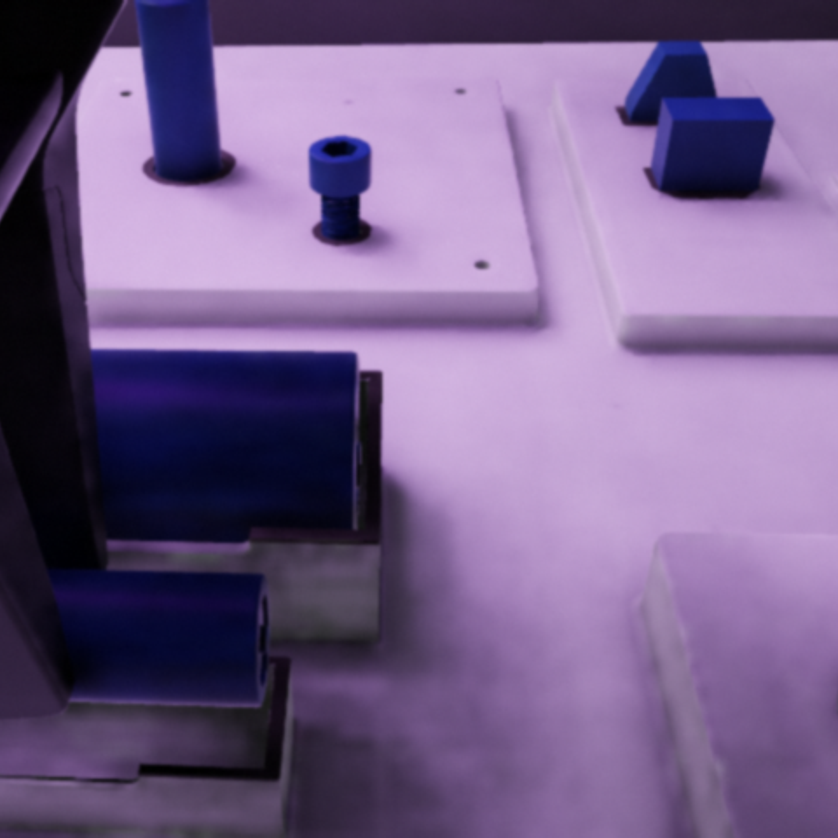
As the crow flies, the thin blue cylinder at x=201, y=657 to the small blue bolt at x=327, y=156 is 0.131 m.
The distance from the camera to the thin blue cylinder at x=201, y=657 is 0.121 m.
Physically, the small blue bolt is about 0.021 m in length.
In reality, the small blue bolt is 0.012 m wide.
